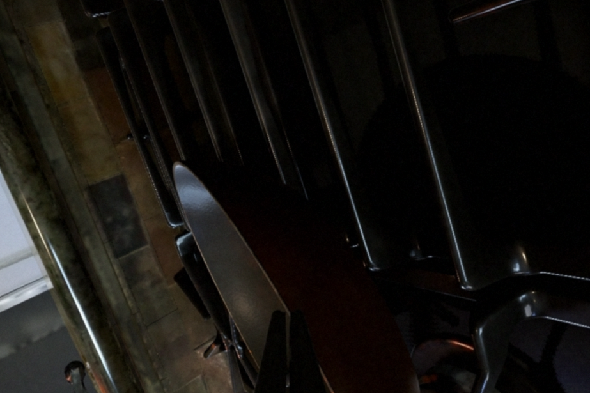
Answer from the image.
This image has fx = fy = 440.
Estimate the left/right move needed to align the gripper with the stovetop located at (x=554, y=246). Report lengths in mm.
102 millimetres to the right
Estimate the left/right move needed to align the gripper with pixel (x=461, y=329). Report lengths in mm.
105 millimetres to the right
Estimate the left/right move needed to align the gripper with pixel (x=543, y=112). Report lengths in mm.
105 millimetres to the right
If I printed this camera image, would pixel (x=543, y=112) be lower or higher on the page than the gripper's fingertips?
Higher
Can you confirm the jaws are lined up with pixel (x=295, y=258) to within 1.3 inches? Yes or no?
Yes
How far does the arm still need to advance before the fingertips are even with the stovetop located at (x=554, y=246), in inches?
2.2 inches
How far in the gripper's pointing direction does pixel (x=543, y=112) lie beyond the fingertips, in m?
0.095 metres
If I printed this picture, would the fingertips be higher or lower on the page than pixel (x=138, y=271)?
Lower
